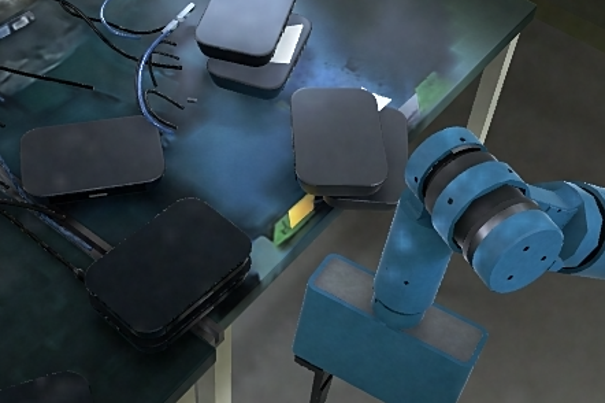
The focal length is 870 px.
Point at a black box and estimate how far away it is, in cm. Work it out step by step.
Pixel: (127, 141)
Edges: (20, 169), (162, 151)
Size in the image = √((162 - 20)² + (169 - 151)²) = 143 px
Actual size ≈ 16.5 cm
Distance from the camera = focal length · actual size / size in the image = 870 · 16.5 / 143 = 100.4 cm
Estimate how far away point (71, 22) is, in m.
1.231
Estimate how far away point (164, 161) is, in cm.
104.6
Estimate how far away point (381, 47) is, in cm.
126.0
